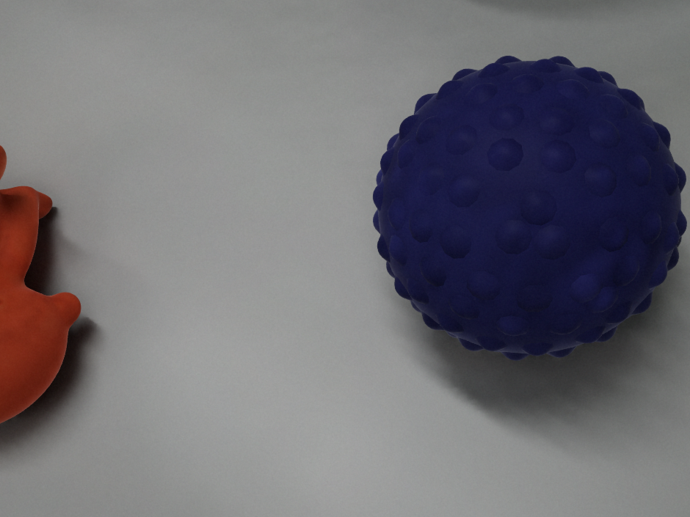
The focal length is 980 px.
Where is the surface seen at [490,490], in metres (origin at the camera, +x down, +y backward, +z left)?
(0.068, -0.286, -0.043)

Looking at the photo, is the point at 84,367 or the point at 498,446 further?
the point at 84,367

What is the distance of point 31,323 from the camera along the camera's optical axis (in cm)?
29.6

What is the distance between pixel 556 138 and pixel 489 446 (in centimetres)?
10.1

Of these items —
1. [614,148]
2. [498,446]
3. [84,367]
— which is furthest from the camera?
[84,367]

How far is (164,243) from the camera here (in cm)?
33.6

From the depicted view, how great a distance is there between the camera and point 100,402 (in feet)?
1.030

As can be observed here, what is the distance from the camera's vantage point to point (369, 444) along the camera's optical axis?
29.7 centimetres

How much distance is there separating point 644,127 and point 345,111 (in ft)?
0.422

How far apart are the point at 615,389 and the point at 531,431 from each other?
0.029 meters

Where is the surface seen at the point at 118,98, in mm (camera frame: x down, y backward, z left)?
(-59, -365, 84)

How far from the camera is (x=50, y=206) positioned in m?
0.342

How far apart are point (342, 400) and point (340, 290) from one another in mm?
37

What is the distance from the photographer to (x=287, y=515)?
0.291 m

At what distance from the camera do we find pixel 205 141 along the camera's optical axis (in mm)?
352

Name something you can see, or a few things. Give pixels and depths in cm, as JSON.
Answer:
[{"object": "purple ball", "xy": [508, 210], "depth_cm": 23.7}]

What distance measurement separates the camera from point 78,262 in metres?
0.337

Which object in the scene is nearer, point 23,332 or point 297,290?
point 23,332
